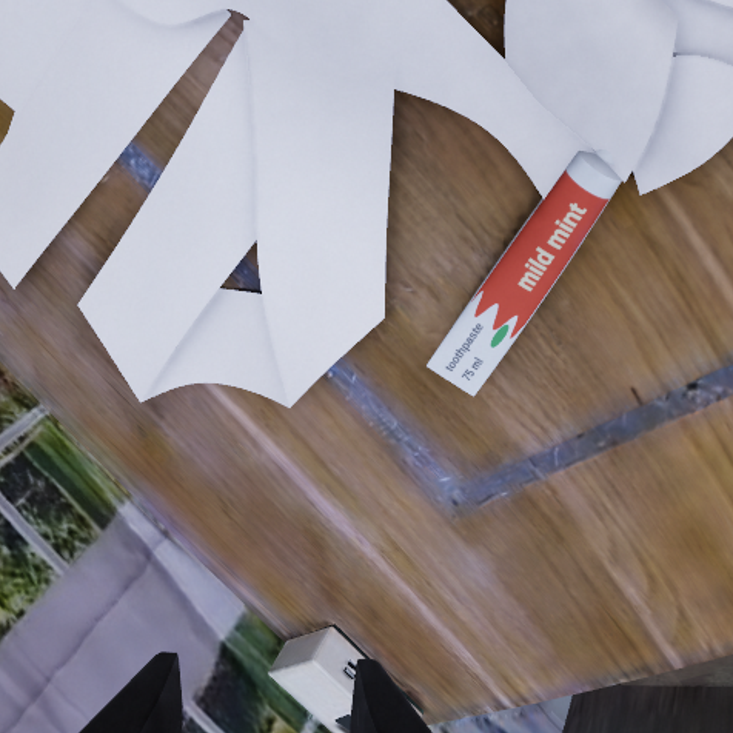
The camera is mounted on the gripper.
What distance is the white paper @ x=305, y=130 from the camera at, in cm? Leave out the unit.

43.5

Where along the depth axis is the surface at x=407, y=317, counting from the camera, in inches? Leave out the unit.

19.6

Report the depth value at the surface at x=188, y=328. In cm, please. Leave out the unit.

53.3

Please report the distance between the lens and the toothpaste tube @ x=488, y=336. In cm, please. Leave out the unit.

47.1

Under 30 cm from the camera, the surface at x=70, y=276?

No.

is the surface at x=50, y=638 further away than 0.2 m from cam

Yes.

